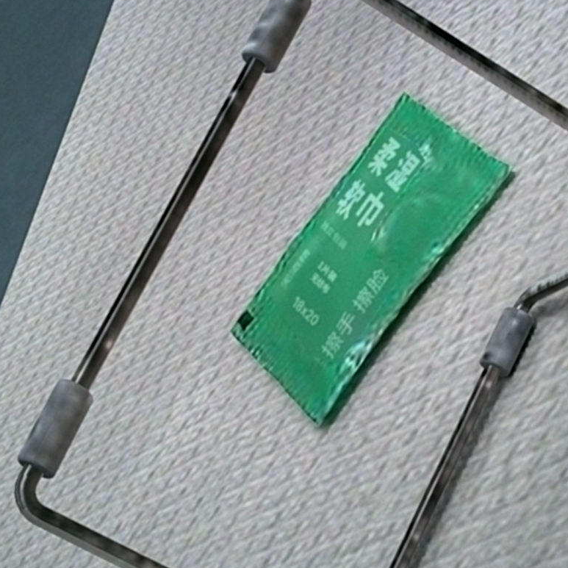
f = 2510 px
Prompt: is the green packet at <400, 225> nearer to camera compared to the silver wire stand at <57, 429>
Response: No.

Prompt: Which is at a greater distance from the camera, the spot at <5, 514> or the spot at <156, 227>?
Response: The spot at <5, 514>.

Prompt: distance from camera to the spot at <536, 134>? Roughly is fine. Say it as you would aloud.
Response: Seventy-six centimetres.

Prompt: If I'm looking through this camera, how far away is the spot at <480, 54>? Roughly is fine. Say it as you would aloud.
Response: Fifty-eight centimetres.

